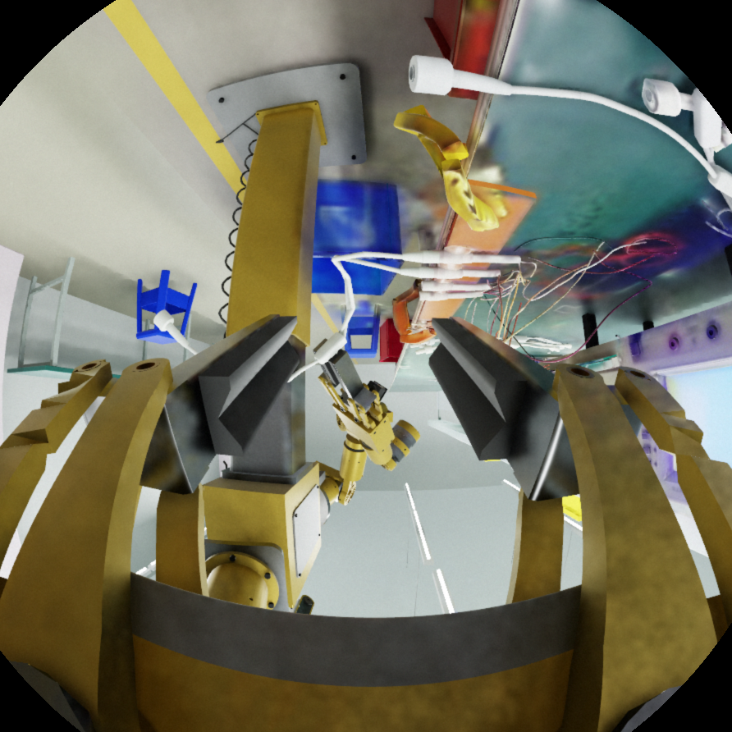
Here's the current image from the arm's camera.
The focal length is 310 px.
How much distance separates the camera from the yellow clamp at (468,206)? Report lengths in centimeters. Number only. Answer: 16.3
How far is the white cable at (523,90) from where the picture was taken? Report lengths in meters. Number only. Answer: 0.090
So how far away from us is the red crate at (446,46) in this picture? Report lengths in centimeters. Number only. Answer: 36.9
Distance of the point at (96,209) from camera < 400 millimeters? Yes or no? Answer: No
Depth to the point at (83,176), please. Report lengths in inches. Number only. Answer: 28.1
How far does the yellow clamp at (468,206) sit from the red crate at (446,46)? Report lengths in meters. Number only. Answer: 0.598
